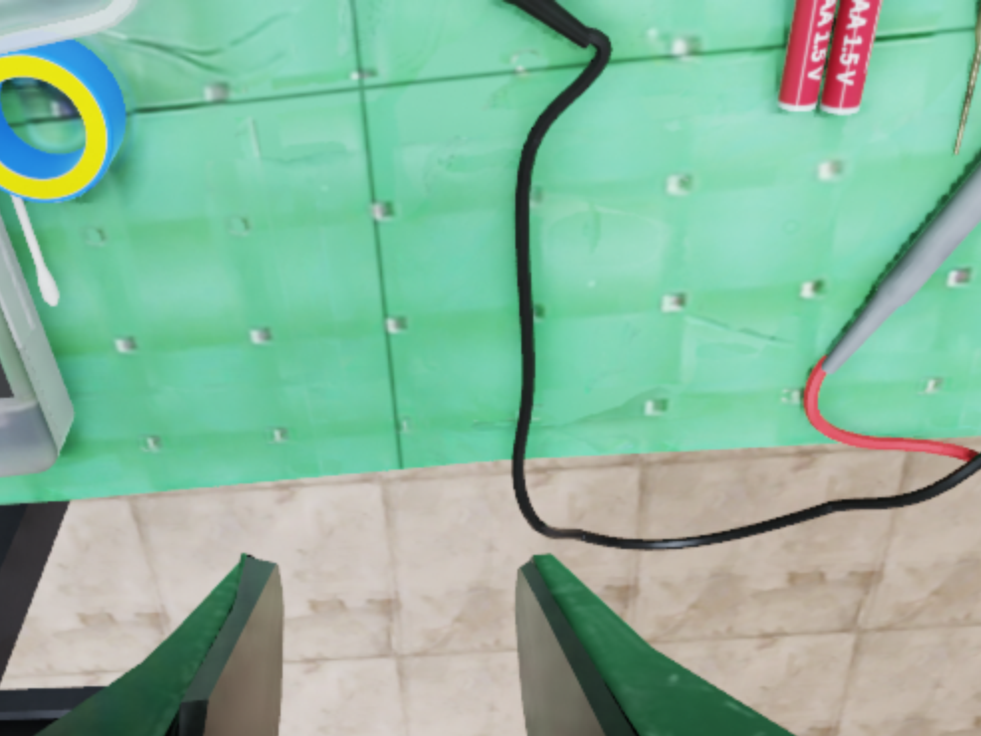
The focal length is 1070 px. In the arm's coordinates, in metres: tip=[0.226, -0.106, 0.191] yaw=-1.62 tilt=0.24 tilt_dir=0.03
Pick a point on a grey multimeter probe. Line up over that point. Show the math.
Grey multimeter probe: at (968, 201)
Going straight down, the gripper lands at: (392, 92)
Gap right in the image ≈ 0.159 m
Gap up in the image ≈ -0.028 m
Image right, in the arm's axes = (cos(yaw), sin(yaw)) = (cos(-1.62), sin(-1.62)) = (-0.049, -0.999)
Image up, in the arm's axes = (-sin(yaw), cos(yaw)) = (0.999, -0.049)
Move = gap right · image right + gap up · image up = 0.159 · (-0.049, -0.999) + (-0.028) · (0.999, -0.049) = (-0.036, -0.157) m
Target = tip + move = (0.226, -0.106) + (-0.036, -0.157) = (0.190, -0.263) m
Distance to move = √((-0.036)² + (-0.157)²) = 0.161 m
Lined up before moving (within 0.02 m)? 0.161 ≥ 0.02, so no
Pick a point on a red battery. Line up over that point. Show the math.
Red battery: at (852, 38)
Going straight down, the gripper lands at: (392, 92)
Gap right in the image ≈ 0.116 m
Gap up in the image ≈ 0.016 m
Image right, in the arm's axes = (cos(yaw), sin(yaw)) = (cos(-1.62), sin(-1.62)) = (-0.049, -0.999)
Image up, in the arm's axes = (-sin(yaw), cos(yaw)) = (0.999, -0.049)
Move = gap right · image right + gap up · image up = 0.116 · (-0.049, -0.999) + 0.016 · (0.999, -0.049) = (0.010, -0.117) m
Target = tip + move = (0.226, -0.106) + (0.010, -0.117) = (0.236, -0.223) m
Distance to move = √(0.010² + (-0.117)²) = 0.117 m
Lined up before moving (within 0.02 m)? 0.117 ≥ 0.02, so no
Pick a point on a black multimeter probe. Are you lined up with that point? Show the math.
Black multimeter probe: at (564, 20)
Going straight down, the gripper lands at: (392, 92)
Gap right in the image ≈ 0.043 m
Gap up in the image ≈ 0.020 m
Image right, in the arm's axes = (cos(yaw), sin(yaw)) = (cos(-1.62), sin(-1.62)) = (-0.049, -0.999)
Image up, in the arm's axes = (-sin(yaw), cos(yaw)) = (0.999, -0.049)
Move = gap right · image right + gap up · image up = 0.043 · (-0.049, -0.999) + 0.020 · (0.999, -0.049) = (0.018, -0.044) m
Target = tip + move = (0.226, -0.106) + (0.018, -0.044) = (0.244, -0.150) m
Distance to move = √(0.018² + (-0.044)²) = 0.048 m
Lined up (within 0.02 m)? 0.048 ≥ 0.02, so no
